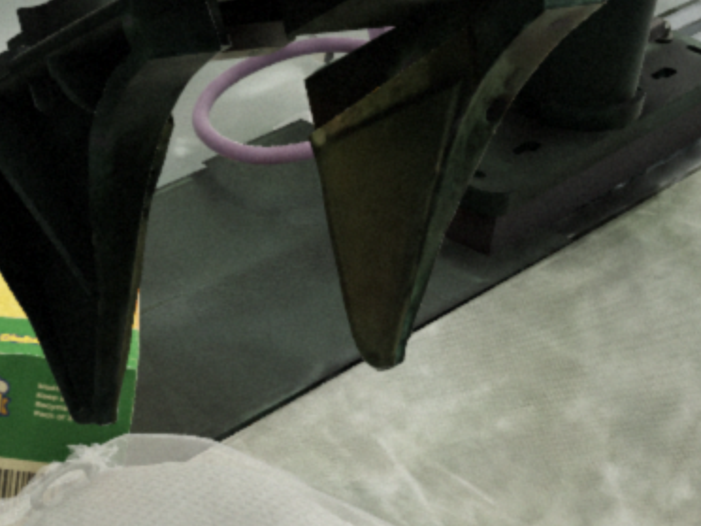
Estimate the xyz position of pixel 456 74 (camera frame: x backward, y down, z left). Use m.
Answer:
(-0.668, -0.046, -0.026)

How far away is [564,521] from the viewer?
2.789ft

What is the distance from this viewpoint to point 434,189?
0.683 meters

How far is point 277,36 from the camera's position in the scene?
0.702m

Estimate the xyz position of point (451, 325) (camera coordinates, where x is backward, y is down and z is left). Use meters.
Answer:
(-0.950, 0.022, -0.035)

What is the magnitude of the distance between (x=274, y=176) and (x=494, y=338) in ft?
0.417

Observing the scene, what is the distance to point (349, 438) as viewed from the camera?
34.32 inches

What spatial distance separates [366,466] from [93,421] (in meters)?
0.217

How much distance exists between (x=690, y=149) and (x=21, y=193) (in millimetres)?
523

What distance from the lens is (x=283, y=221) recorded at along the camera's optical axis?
996 mm

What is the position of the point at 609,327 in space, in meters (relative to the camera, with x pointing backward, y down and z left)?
(-0.969, 0.023, -0.092)

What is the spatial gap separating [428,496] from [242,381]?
0.263 feet

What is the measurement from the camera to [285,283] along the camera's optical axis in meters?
0.955

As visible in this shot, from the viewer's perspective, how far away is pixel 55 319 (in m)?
0.659

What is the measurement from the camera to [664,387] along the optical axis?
3.073ft

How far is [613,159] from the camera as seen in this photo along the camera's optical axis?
1.063 metres
